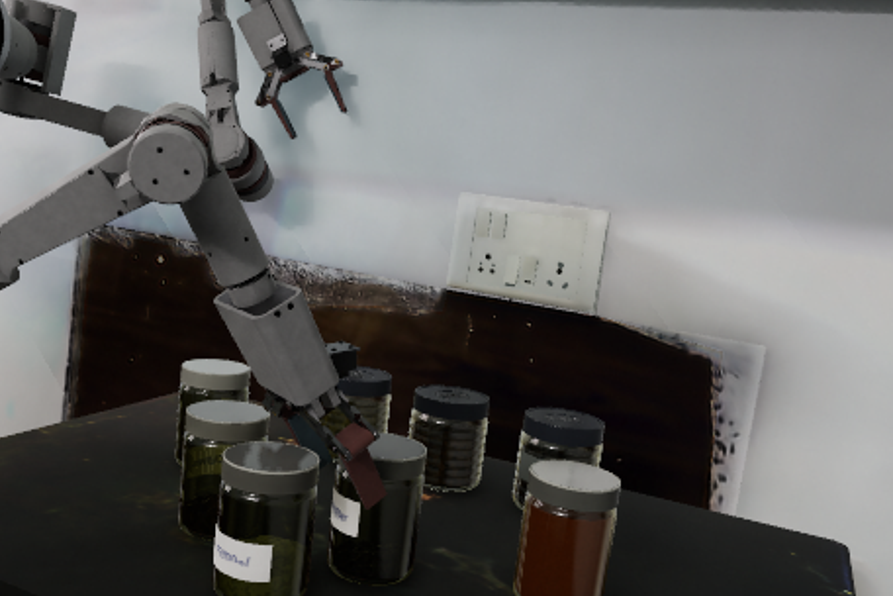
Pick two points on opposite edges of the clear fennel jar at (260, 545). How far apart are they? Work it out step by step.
Real size ≈ 7.4 cm
Edges: (215, 542), (311, 550)
Apparent size = √((311 - 215)² + (550 - 542)²) = 96 px
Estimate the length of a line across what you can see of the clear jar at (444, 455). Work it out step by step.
Real size ≈ 8.2 cm
Edges: (440, 489), (449, 419)
Apparent size = √((449 - 440)² + (489 - 419)²) = 71 px
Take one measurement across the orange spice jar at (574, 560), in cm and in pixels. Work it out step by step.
Real size ≈ 7.6 cm
Edges: (517, 551), (609, 566)
Apparent size = √((609 - 517)² + (566 - 551)²) = 93 px
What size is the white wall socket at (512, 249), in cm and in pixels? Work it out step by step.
Real size ≈ 22.5 cm
Edges: (452, 241), (602, 262)
Apparent size = √((602 - 452)² + (262 - 241)²) = 151 px
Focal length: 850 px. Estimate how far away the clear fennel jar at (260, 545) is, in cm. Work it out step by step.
Depth = focal length · real size / apparent size = 850 · 7.4 / 96 = 65.5 cm
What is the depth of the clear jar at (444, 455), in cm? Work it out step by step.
Depth = focal length · real size / apparent size = 850 · 8.2 / 71 = 98.2 cm
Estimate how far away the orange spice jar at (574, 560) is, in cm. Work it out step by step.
Depth = focal length · real size / apparent size = 850 · 7.6 / 93 = 69.5 cm
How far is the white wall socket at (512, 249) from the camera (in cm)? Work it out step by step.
Depth = focal length · real size / apparent size = 850 · 22.5 / 151 = 126.7 cm
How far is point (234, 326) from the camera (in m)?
0.654
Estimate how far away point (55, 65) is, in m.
1.290
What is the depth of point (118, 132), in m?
1.240
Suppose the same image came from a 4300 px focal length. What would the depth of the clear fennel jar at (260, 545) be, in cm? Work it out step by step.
Depth = focal length · real size / apparent size = 4300 · 7.4 / 96 = 331.5 cm
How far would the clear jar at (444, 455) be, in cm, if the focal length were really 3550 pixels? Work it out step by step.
Depth = focal length · real size / apparent size = 3550 · 8.2 / 71 = 410.0 cm
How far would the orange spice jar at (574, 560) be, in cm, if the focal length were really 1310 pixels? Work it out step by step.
Depth = focal length · real size / apparent size = 1310 · 7.6 / 93 = 107.1 cm
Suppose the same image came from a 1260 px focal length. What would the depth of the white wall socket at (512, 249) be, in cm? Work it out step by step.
Depth = focal length · real size / apparent size = 1260 · 22.5 / 151 = 187.7 cm
